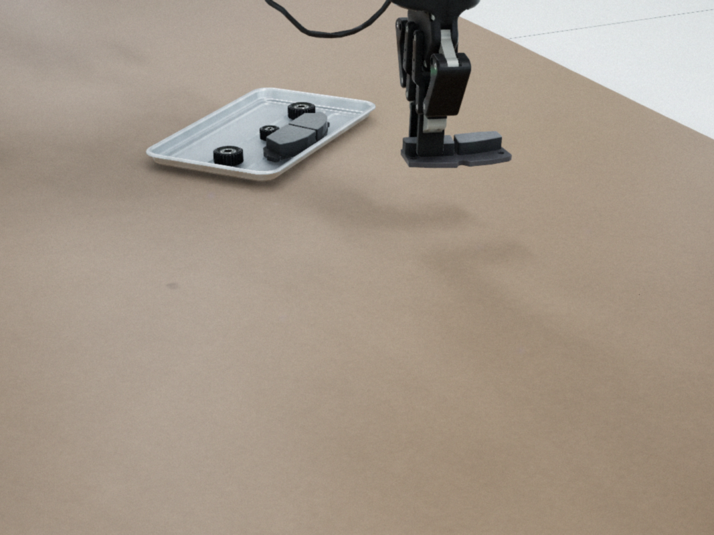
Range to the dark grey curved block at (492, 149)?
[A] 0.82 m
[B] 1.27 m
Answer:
B
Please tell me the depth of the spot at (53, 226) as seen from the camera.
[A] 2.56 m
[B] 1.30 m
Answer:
B
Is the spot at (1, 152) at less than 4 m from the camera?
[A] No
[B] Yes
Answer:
B
